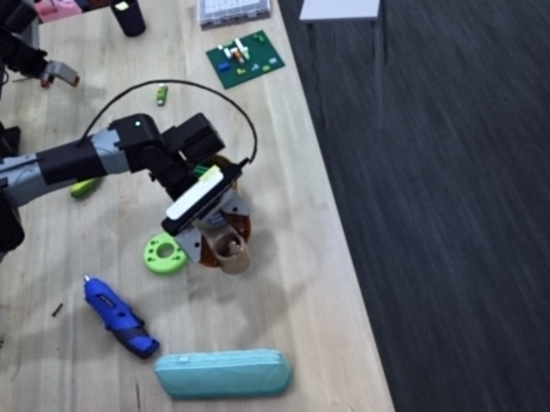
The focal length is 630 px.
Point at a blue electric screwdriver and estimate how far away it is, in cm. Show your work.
Location: (108, 307)
Edge pixels: (104, 328), (127, 304)
Apparent size = sqrt((127 - 104)^2 + (328 - 304)^2) = 33 px
Actual size: about 5.7 cm
Distance from the camera = focal length * actual size / apparent size = 630 * 5.7 / 33 = 108.8 cm
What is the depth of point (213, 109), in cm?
147.8
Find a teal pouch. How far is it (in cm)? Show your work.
Location: (253, 365)
Edge pixels: (157, 376), (290, 370)
Apparent size = sqrt((290 - 157)^2 + (376 - 370)^2) = 133 px
Actual size: about 21.7 cm
Distance from the camera = focal length * actual size / apparent size = 630 * 21.7 / 133 = 102.8 cm
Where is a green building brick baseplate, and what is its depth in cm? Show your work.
Location: (251, 55)
Edge pixels: (214, 70), (274, 46)
Apparent size = sqrt((274 - 214)^2 + (70 - 46)^2) = 65 px
Actual size: about 15.9 cm
Distance from the camera = focal length * actual size / apparent size = 630 * 15.9 / 65 = 154.1 cm
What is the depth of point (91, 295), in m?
1.176
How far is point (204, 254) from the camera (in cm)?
109.3
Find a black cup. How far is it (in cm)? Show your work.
Location: (132, 15)
Edge pixels: (117, 20), (141, 12)
Apparent size = sqrt((141 - 117)^2 + (20 - 12)^2) = 25 px
Actual size: about 6.6 cm
Distance from the camera = focal length * actual size / apparent size = 630 * 6.6 / 25 = 166.3 cm
